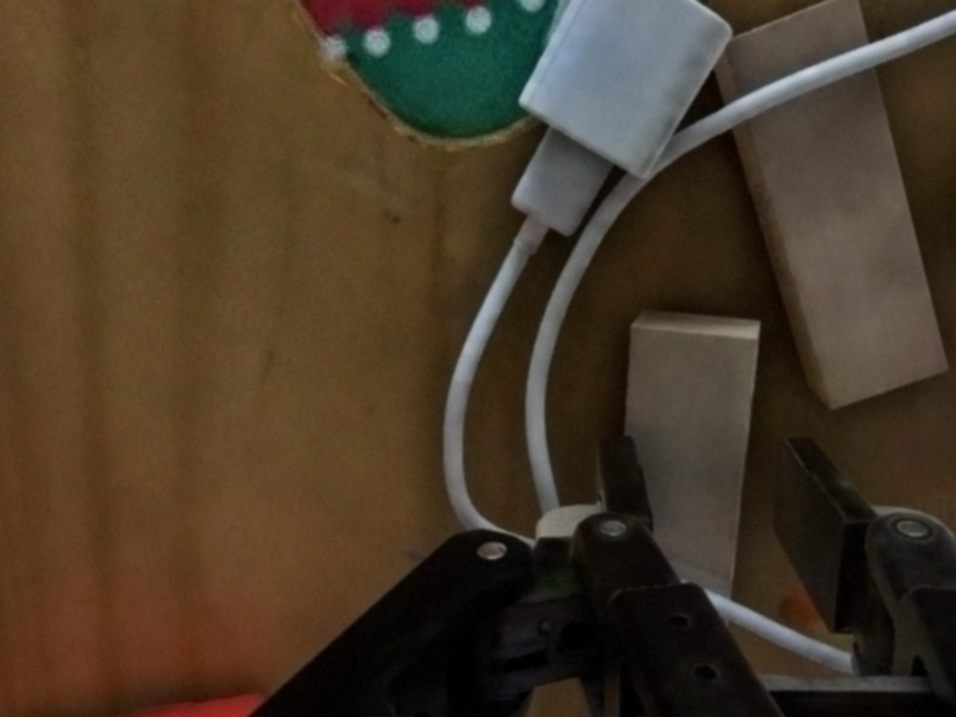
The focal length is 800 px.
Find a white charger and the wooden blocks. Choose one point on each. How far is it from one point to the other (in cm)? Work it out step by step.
White charger: pixel (590, 72), depth ≈ 13.1 cm
Wooden blocks: pixel (854, 223), depth ≈ 15.1 cm
Difference across the image ≈ 5.6 cm
Depth difference = 15.1 − 13.1 = 2.0 cm
Total distance = √(difference across the image² + depth difference²) = √(5.6² + 2.0²) = 5.9 cm
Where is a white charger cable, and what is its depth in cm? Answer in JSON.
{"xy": [770, 97], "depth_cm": 13.7}
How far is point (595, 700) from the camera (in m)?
0.117
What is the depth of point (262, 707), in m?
0.084
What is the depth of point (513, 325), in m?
0.172
